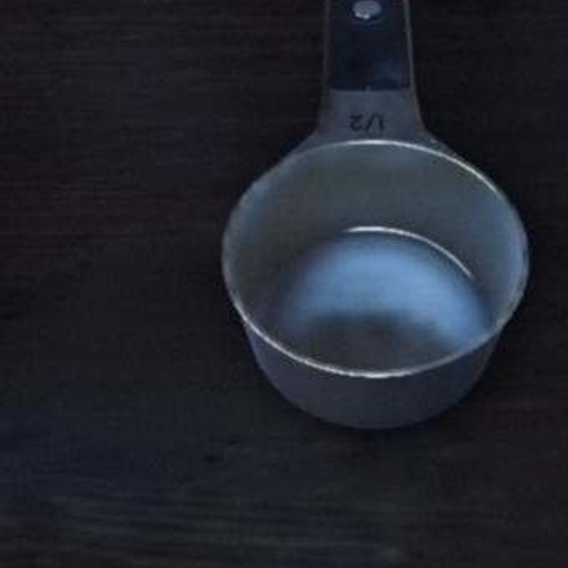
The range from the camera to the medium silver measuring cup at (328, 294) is 8.9 in.
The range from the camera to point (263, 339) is 7.3 in.
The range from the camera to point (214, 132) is 10.7 in.
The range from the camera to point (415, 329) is 8.6 in.
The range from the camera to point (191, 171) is 10.3 in.
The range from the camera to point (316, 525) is 7.5 in.
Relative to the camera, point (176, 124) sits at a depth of 10.8 in.
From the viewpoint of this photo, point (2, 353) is 8.8 in away.
